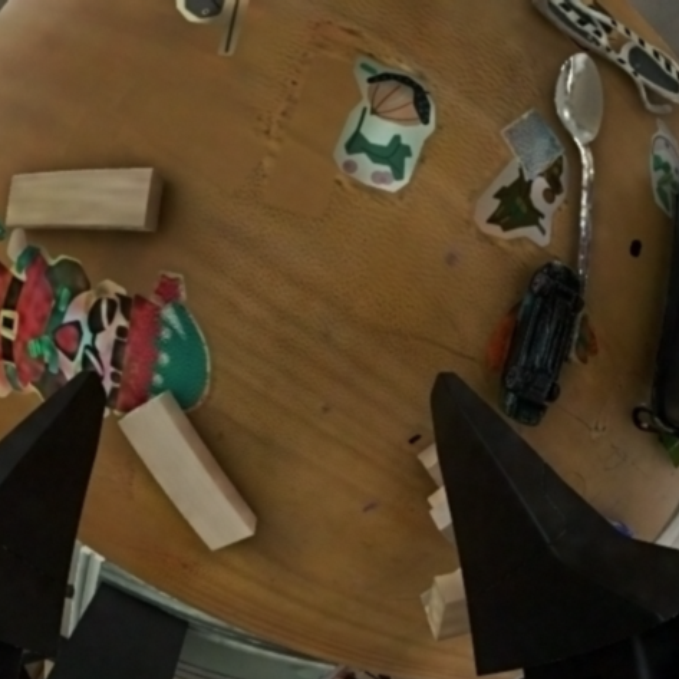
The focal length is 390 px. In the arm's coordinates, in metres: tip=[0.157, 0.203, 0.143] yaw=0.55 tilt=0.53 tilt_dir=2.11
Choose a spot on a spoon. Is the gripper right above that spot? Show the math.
Spoon: pixel (586, 121)
Spot straight below the gripper: (275, 342)
Offset right in the picture ~ 0.161 m
Offset up in the picture ~ 0.119 m
Picture right, in the arm's axes = (cos(yaw), sin(yaw)) = (cos(0.55), sin(0.55)) = (0.853, 0.523)
Picture up, in the arm's axes = (-sin(yaw), cos(yaw)) = (-0.523, 0.853)
Move = offset right * picture right + offset up * picture up = 0.161 * (0.853, 0.523) + 0.119 * (-0.523, 0.853) = (0.075, 0.186) m
New position = tip + move = (0.157, 0.203) + (0.075, 0.186) = (0.232, 0.389) m
Distance to move = sqrt(0.075**2 + 0.186**2) = 0.201 m
Lined up (within 0.02 m)? 0.201 >= 0.02, so no
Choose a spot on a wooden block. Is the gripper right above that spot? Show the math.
Wooden block: pixel (33, 193)
Spot straight below the gripper: (275, 342)
Offset right in the picture ~ -0.108 m
Offset up in the picture ~ 0.070 m
Picture right, in the arm's axes = (cos(yaw), sin(yaw)) = (cos(0.55), sin(0.55)) = (0.853, 0.523)
Picture up, in the arm's axes = (-sin(yaw), cos(yaw)) = (-0.523, 0.853)
Move = offset right * picture right + offset up * picture up = -0.108 * (0.853, 0.523) + 0.070 * (-0.523, 0.853) = (-0.129, 0.003) m
New position = tip + move = (0.157, 0.203) + (-0.129, 0.003) = (0.028, 0.206) m
Distance to move = sqrt((-0.129)**2 + 0.003**2) = 0.129 m
Lined up (within 0.02 m)? 0.129 >= 0.02, so no
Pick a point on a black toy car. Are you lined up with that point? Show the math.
Black toy car: pixel (528, 386)
Spot straight below the gripper: (275, 342)
Offset right in the picture ~ 0.107 m
Offset up in the picture ~ -0.015 m
Picture right, in the arm's axes = (cos(yaw), sin(yaw)) = (cos(0.55), sin(0.55)) = (0.853, 0.523)
Picture up, in the arm's axes = (-sin(yaw), cos(yaw)) = (-0.523, 0.853)
Move = offset right * picture right + offset up * picture up = 0.107 * (0.853, 0.523) + (-0.015) * (-0.523, 0.853) = (0.099, 0.043) m
New position = tip + move = (0.157, 0.203) + (0.099, 0.043) = (0.256, 0.246) m
Distance to move = sqrt(0.099**2 + 0.043**2) = 0.108 m
Lined up (within 0.02 m)? 0.108 >= 0.02, so no
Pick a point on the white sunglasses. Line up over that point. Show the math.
White sunglasses: pixel (573, 15)
Spot straight below the gripper: (275, 342)
Offset right in the picture ~ 0.160 m
Offset up in the picture ~ 0.185 m
Picture right, in the arm's axes = (cos(yaw), sin(yaw)) = (cos(0.55), sin(0.55)) = (0.853, 0.523)
Picture up, in the arm's axes = (-sin(yaw), cos(yaw)) = (-0.523, 0.853)
Move = offset right * picture right + offset up * picture up = 0.160 * (0.853, 0.523) + 0.185 * (-0.523, 0.853) = (0.040, 0.241) m
New position = tip + move = (0.157, 0.203) + (0.040, 0.241) = (0.197, 0.444) m
Distance to move = sqrt(0.040**2 + 0.241**2) = 0.244 m
Lined up to begin with (within 0.02 m)? 0.244 >= 0.02, so no
